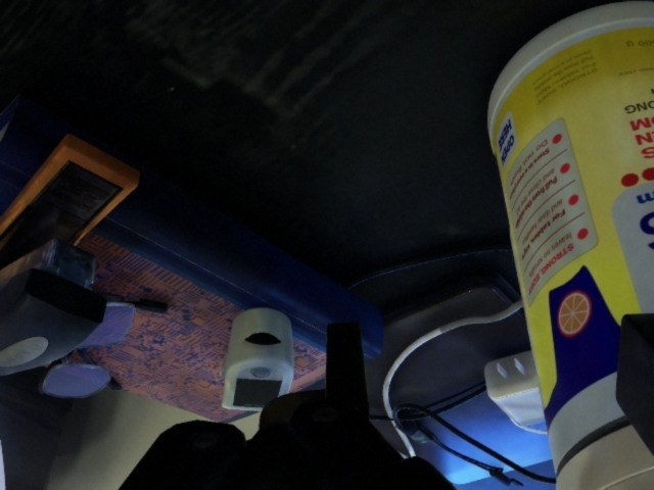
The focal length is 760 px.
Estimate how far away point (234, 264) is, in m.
0.391
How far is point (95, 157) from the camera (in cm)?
31.5
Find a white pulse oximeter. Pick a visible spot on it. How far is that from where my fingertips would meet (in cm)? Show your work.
Where the fingertips would meet: pixel (485, 349), depth ≈ 17.1 cm
White pulse oximeter: pixel (257, 330), depth ≈ 40.0 cm
Forward = object depth - fingertip depth = 40.0 - 17.1 = 22.9 cm
Right of the fingertips ≈ -7.2 cm
Down from the fingertips ≈ 2.1 cm
Total distance = √(forward² + right² + down²) = √(22.9² + (-7.2)² + 2.1²) = 24.1 cm
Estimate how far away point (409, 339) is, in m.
0.508
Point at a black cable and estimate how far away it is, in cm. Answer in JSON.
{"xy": [394, 412], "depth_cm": 55.6}
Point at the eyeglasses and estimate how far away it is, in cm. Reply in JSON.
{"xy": [117, 329], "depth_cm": 40.1}
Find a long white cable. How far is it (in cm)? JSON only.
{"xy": [506, 311], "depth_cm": 44.4}
